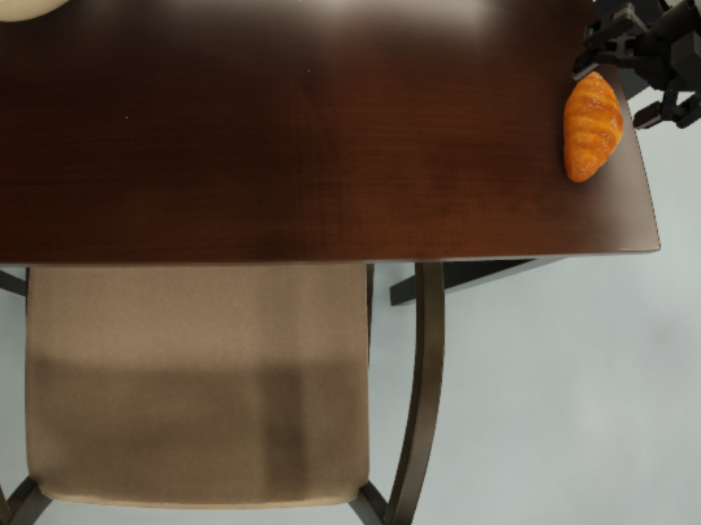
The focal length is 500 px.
The orange croissant located at (591,112) sits 455 mm from the camera.
The distance between the lens and the surface at (135,170) is 364 mm.
The photo places the surface at (109,112) at a depth of 366 mm.
From the viewpoint of this photo, the surface at (27,338) is 570 mm away.
